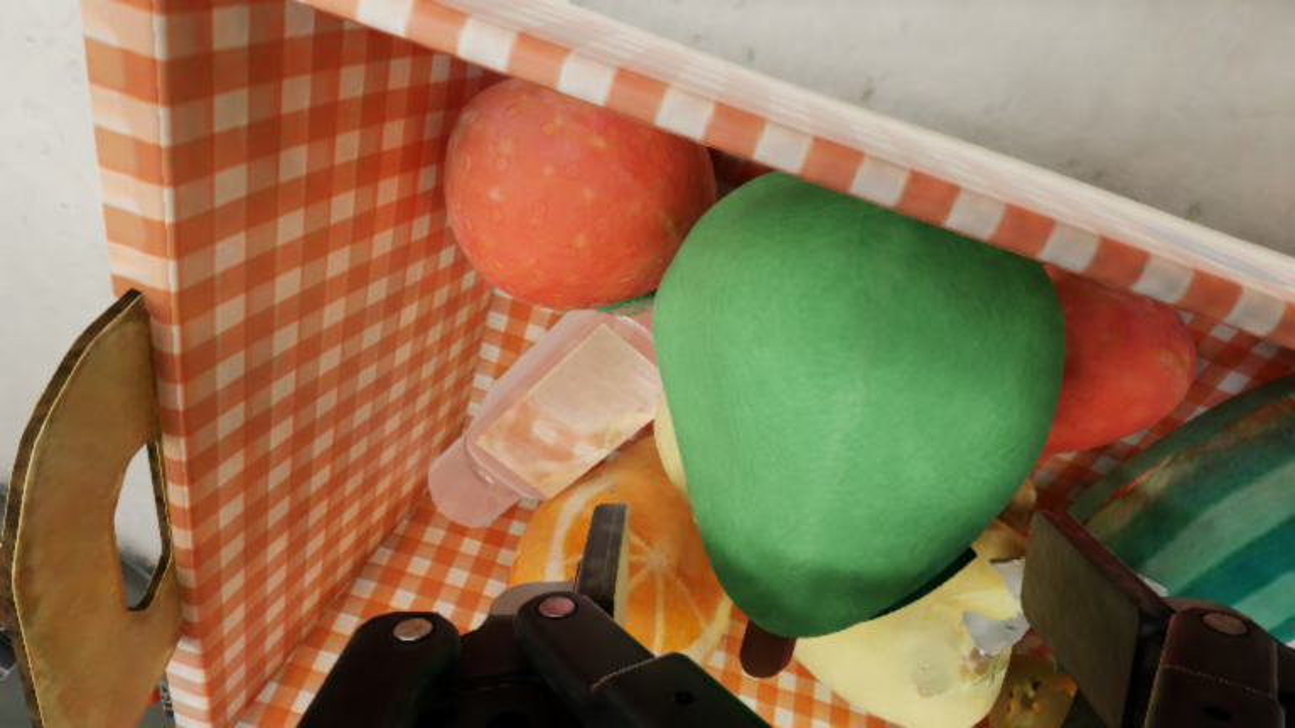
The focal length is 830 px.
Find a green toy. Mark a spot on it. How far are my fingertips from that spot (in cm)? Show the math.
Where the fingertips would meet: at (815, 530), depth ≈ 16.9 cm
Green toy: at (828, 358), depth ≈ 10.7 cm
Forward = object depth - fingertip depth = 10.7 - 16.9 = -6.2 cm
Right of the fingertips ≈ -1.1 cm
Down from the fingertips ≈ -3.5 cm
Straight-line distance = sqrt(forward^2 + right^2 + down^2) = sqrt((-6.2)^2 + (-1.1)^2 + (-3.5)^2) = 7.2 cm
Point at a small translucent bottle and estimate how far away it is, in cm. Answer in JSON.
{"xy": [592, 376], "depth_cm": 19.0}
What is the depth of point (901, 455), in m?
0.114
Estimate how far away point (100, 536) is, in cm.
11.6
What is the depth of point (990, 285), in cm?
10.7
